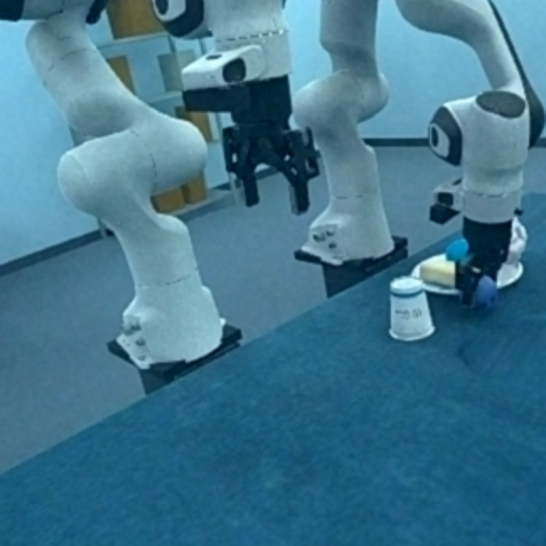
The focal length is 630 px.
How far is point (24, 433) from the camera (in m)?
2.391
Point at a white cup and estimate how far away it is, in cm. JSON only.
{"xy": [412, 312], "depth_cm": 101.3}
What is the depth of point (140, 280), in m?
1.045
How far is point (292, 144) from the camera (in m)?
0.721
